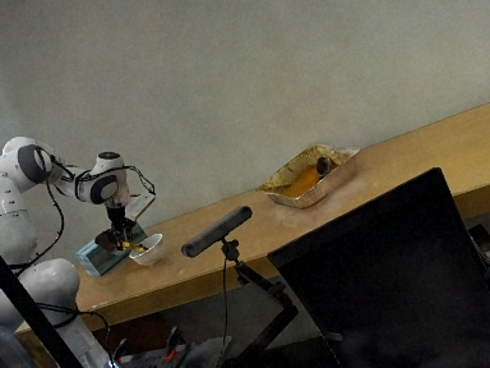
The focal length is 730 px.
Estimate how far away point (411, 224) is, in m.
1.782
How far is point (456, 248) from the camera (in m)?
1.847
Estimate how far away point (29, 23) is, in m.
2.584
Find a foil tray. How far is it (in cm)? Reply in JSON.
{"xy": [304, 189], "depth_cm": 239.3}
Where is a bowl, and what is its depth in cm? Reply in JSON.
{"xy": [147, 258], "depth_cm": 242.6}
